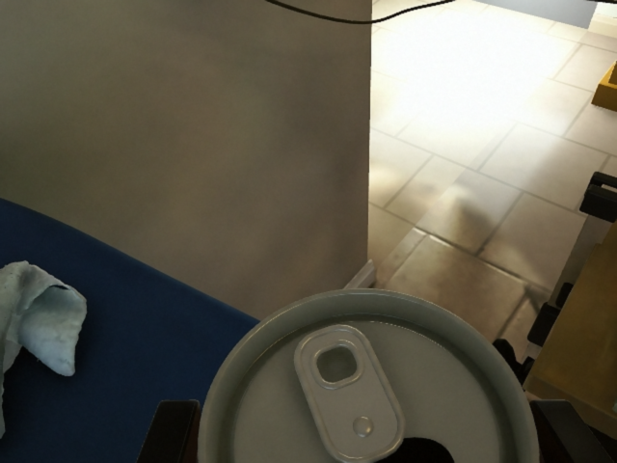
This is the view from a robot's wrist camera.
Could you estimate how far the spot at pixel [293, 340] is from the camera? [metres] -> Around 0.099 m
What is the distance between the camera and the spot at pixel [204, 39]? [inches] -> Around 24.8 in
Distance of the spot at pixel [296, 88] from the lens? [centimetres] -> Around 81.2 cm
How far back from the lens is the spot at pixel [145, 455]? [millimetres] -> Around 84 mm
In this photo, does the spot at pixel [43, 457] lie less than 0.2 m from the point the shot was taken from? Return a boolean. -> False
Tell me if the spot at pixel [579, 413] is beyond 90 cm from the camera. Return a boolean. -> False
